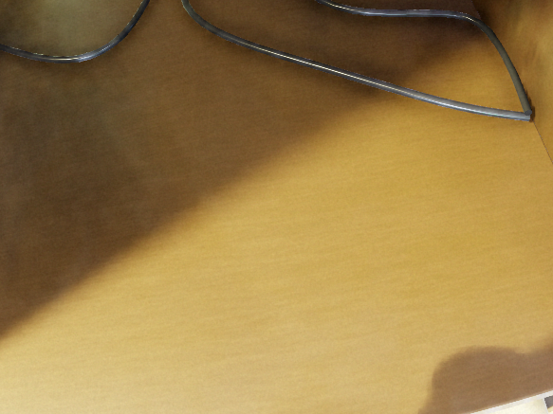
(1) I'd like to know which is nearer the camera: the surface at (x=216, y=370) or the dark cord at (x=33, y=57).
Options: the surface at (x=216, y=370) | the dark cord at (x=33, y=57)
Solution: the surface at (x=216, y=370)
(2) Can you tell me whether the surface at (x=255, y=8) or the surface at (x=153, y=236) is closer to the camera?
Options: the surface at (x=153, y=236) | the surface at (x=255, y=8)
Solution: the surface at (x=153, y=236)
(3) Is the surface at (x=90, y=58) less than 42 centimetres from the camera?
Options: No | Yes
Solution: Yes
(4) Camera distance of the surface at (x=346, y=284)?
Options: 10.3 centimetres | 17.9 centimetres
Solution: 17.9 centimetres
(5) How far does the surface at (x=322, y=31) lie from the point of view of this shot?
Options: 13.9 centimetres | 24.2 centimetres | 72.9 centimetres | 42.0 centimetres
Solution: 24.2 centimetres
